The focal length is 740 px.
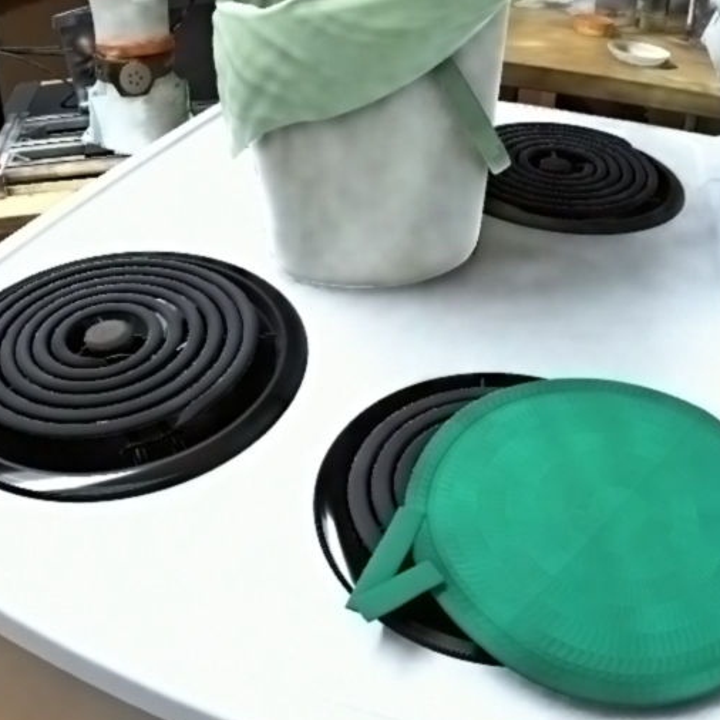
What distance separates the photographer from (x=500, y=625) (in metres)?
0.282

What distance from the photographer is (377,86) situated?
38.9 cm

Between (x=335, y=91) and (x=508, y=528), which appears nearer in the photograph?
(x=508, y=528)

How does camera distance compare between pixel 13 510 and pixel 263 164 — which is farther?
pixel 263 164

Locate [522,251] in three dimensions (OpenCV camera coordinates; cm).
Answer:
(12.5, -8.2, 55.4)

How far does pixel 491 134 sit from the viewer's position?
0.420 meters

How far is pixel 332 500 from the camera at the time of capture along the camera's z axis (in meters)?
0.355

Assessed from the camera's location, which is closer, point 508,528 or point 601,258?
point 508,528

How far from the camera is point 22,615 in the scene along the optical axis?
291mm

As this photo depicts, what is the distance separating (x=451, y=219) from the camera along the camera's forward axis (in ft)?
1.619

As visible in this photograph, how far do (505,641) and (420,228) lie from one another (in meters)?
0.287

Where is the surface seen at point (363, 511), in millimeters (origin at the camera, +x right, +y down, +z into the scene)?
(1, 70, 339)

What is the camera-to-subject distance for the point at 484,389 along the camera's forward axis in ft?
1.328

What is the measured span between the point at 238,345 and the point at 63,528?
6.18 inches

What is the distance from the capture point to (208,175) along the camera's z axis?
659mm

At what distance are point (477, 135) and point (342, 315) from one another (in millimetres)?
146

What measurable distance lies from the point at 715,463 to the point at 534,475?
9.7 centimetres
